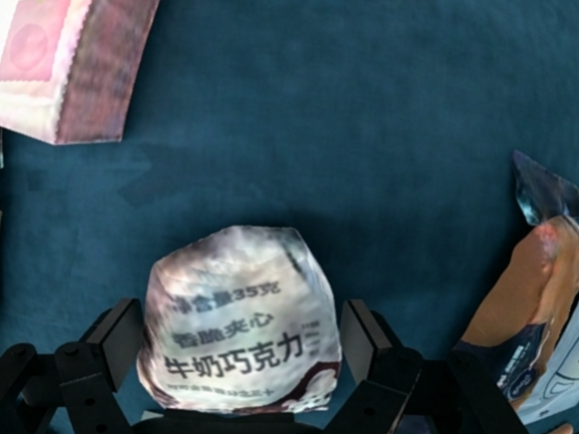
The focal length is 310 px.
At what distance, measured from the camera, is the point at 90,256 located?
13.1cm

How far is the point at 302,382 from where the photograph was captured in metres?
0.117

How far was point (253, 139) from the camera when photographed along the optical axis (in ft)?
0.418

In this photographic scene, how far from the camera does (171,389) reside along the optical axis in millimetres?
110

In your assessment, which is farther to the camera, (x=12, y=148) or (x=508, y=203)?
(x=508, y=203)

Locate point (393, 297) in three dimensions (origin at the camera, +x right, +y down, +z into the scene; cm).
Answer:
(5.6, 4.2, 15.4)

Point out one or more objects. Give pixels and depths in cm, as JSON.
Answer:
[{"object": "pink box", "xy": [52, 10], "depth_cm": 6.0}]

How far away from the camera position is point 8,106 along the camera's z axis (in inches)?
2.57

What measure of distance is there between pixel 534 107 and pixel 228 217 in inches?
7.43

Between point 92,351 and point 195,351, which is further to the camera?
point 195,351

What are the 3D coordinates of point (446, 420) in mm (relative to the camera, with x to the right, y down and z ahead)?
(52, 63, 75)

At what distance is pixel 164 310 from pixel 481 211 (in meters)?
0.163

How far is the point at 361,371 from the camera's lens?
96mm

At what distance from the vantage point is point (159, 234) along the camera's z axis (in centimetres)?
13.2

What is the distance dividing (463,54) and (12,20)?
195mm

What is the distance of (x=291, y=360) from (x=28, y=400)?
0.100 meters

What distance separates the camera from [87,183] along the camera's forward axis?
0.122 m

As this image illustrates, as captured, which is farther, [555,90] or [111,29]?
[555,90]
